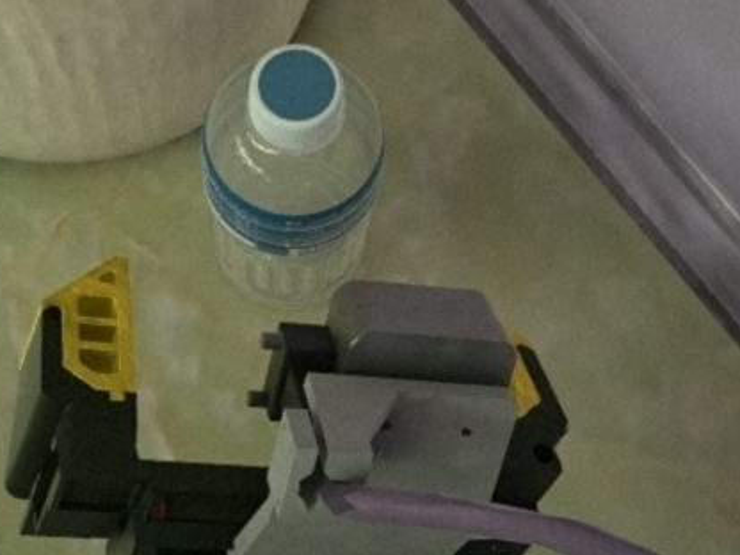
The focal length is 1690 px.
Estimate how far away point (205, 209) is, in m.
0.698
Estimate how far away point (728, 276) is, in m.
0.702
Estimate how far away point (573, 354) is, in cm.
67.6
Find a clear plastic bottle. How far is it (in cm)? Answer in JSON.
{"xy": [281, 232], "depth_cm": 57.7}
